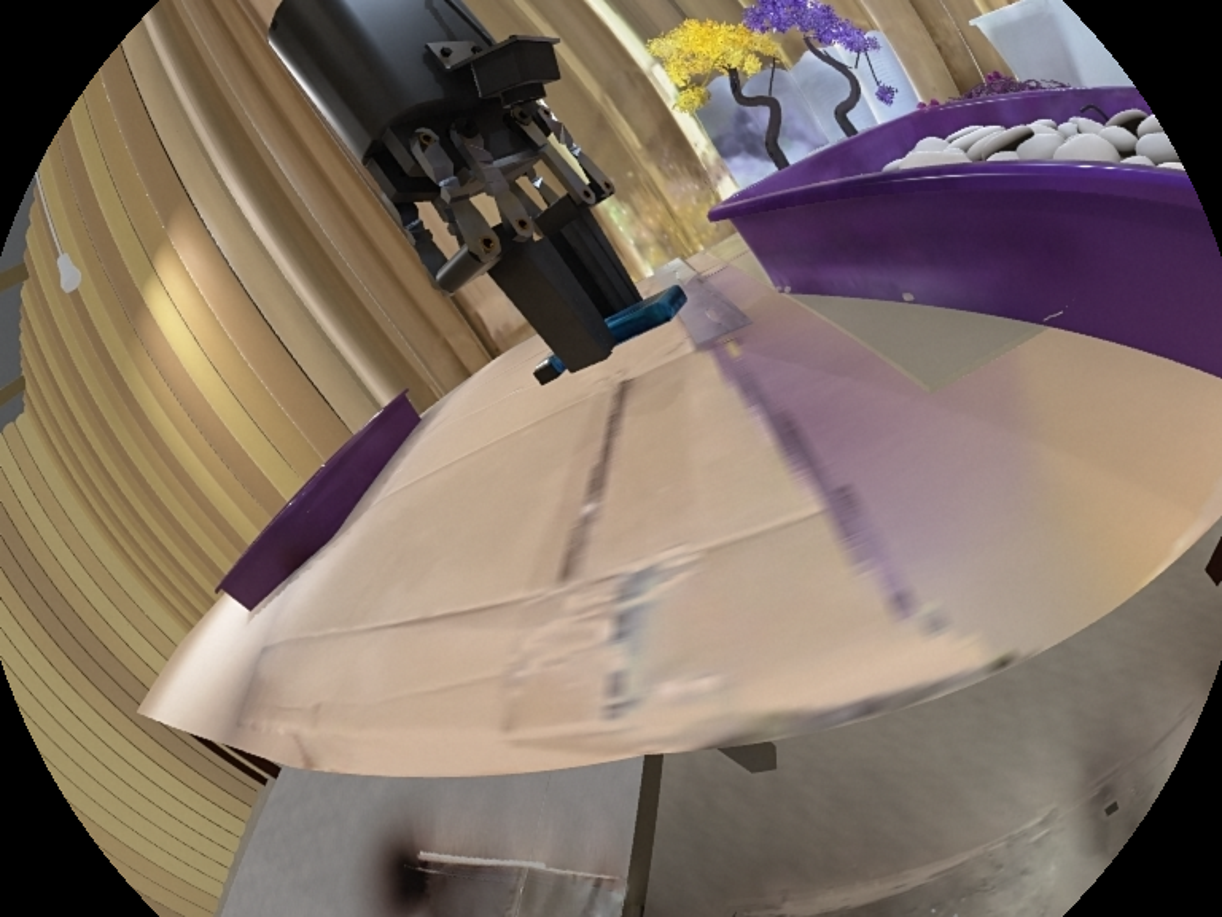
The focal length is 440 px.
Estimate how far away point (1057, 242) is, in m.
0.054
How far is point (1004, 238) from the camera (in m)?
0.068
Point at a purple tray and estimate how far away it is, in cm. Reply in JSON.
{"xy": [280, 558], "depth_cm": 31.2}
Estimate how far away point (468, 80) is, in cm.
12.4
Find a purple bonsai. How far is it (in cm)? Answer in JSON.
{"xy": [850, 39], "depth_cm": 24.8}
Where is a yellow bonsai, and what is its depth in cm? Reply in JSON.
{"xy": [677, 45], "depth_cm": 26.0}
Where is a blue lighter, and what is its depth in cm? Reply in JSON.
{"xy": [646, 320], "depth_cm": 16.6}
